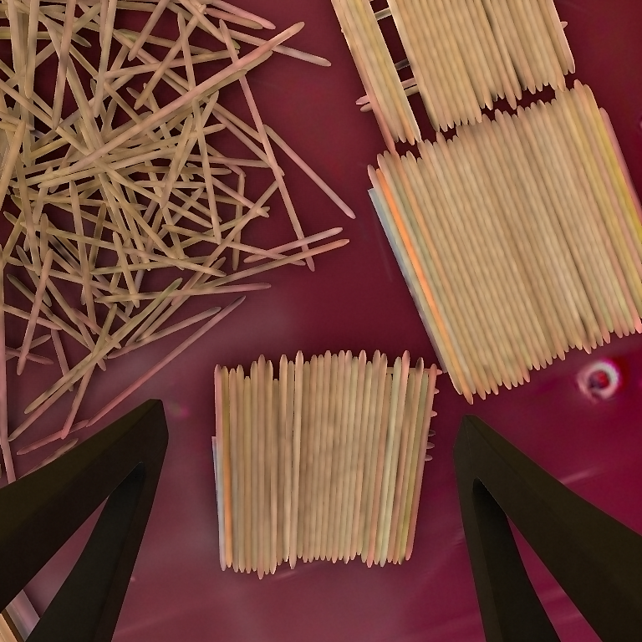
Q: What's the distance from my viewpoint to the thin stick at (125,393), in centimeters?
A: Its depth is about 12.4 cm.
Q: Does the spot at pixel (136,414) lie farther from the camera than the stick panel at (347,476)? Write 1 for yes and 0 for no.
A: 0
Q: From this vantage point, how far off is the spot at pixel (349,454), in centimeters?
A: 12.3 cm.
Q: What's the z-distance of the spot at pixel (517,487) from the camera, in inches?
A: About 3.1 in.
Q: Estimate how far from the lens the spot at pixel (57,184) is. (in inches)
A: Depth: 4.5 in.
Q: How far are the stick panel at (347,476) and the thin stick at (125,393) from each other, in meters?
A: Roughly 0.067 m.
